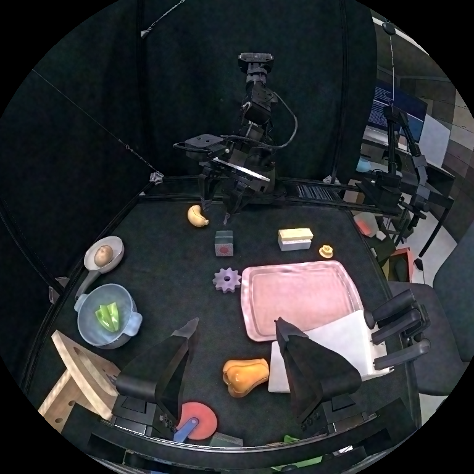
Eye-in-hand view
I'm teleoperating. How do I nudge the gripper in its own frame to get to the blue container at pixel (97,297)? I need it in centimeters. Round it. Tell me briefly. It's 26 cm left, 9 cm down and 11 cm forward.
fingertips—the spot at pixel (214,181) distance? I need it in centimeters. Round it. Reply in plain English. Straight-line range from the fingertips to the spot at pixel (214,181): 31 cm.
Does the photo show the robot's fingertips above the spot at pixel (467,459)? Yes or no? Yes.
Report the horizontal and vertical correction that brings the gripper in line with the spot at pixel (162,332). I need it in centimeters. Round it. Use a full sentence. Pointing the fingers straight at the spot at pixel (162,332) calls for a shift of 12 cm left and 13 cm down.
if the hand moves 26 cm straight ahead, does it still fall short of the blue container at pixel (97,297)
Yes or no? no
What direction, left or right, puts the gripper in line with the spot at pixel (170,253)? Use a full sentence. Measured against the claw, the spot at pixel (170,253) lies left.
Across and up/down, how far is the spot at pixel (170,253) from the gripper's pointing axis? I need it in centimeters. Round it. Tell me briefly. Shift 15 cm left and 6 cm down.
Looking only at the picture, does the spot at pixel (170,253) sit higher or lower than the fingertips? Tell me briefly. The spot at pixel (170,253) is higher in the picture.
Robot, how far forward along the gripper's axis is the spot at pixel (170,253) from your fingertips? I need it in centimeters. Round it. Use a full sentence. Ignoring sideways offset, the spot at pixel (170,253) is ahead of the fingertips along the gripper's pointing direction by 26 cm.
